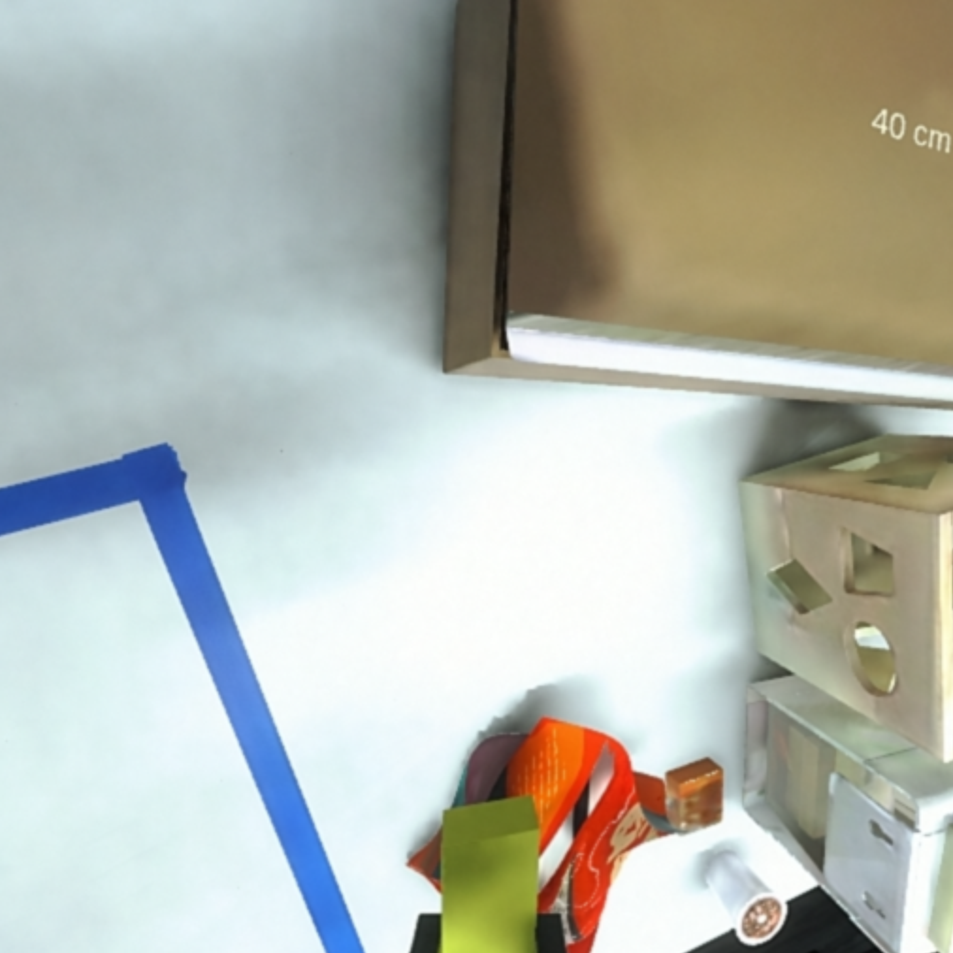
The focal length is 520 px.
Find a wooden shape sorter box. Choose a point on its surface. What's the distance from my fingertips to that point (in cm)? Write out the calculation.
Where the fingertips would meet: pixel (489, 952), depth ≈ 13.7 cm
Wooden shape sorter box: pixel (878, 541), depth ≈ 28.5 cm
Forward = object depth - fingertip depth = 28.5 - 13.7 = 14.8 cm
Right of the fingertips ≈ 21.0 cm
Down from the fingertips ≈ -10.0 cm
Total distance = √(forward² + right² + down²) = √(14.8² + 21.0² + (-10.0)²) = 27.6 cm
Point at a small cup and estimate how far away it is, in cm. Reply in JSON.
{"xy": [763, 914], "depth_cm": 40.9}
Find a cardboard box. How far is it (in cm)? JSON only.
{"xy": [660, 72], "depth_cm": 18.4}
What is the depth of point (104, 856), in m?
0.320
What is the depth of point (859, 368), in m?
0.220
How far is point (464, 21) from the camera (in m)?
0.259
